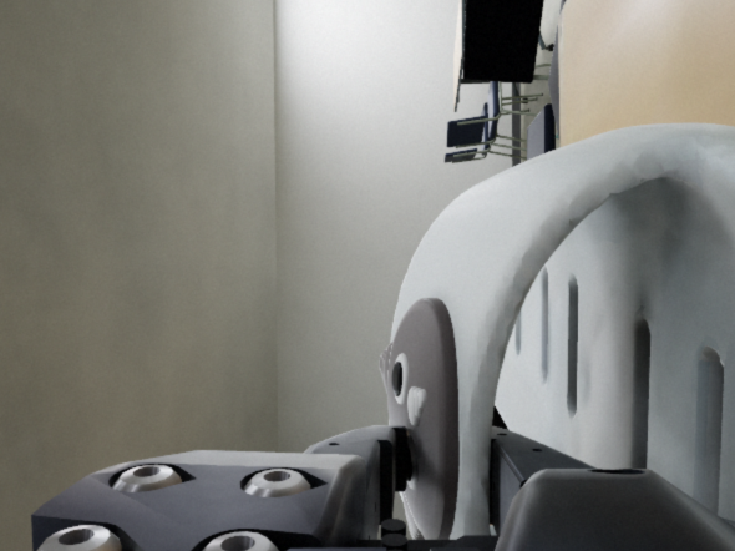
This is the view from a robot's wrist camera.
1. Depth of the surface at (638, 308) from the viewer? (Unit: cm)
12.5 centimeters
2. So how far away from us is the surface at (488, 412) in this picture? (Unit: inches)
4.0 inches
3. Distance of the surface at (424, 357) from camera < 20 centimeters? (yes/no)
Yes
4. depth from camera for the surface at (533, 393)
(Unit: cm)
21.9 centimeters
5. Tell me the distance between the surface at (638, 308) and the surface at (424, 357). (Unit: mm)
43 millimeters
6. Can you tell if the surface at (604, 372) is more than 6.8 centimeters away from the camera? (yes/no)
Yes
